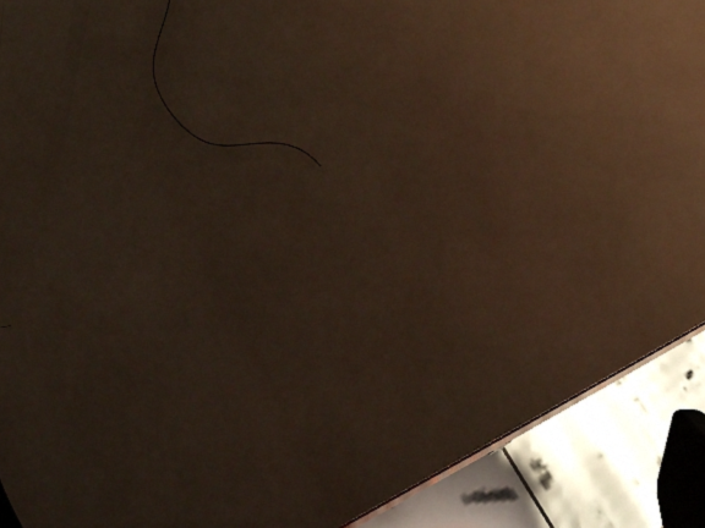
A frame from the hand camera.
In the real scene, the point at (x=356, y=257) and the point at (x=610, y=347) are separated by 5.7 centimeters, point to point.
The distance from the camera to the point at (x=447, y=210) comes out to 23.0 centimeters.
A string stretched from the point at (x=256, y=406) to the point at (x=703, y=242) would measure 10.7 centimeters.
